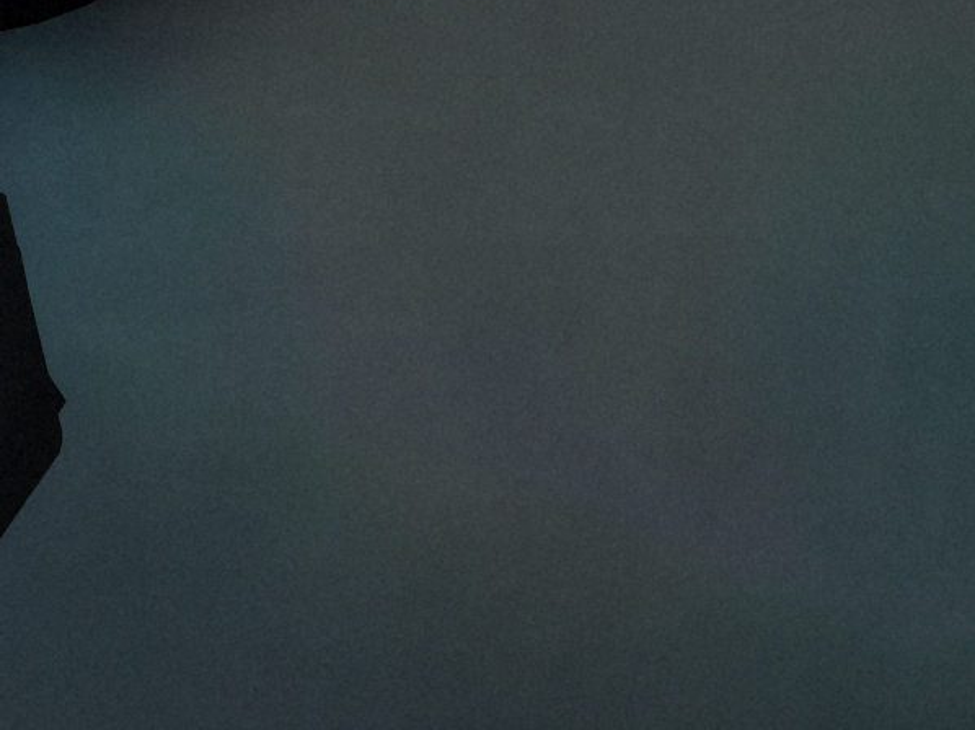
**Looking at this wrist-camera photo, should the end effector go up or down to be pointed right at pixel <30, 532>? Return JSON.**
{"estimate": "down"}

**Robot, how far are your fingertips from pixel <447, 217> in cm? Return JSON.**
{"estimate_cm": 6.4}

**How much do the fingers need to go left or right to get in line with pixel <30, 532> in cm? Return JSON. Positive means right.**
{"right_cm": -6.4}

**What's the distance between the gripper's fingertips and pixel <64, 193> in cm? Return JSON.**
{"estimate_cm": 8.1}

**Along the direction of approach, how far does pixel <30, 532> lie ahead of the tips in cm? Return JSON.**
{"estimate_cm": 5.9}

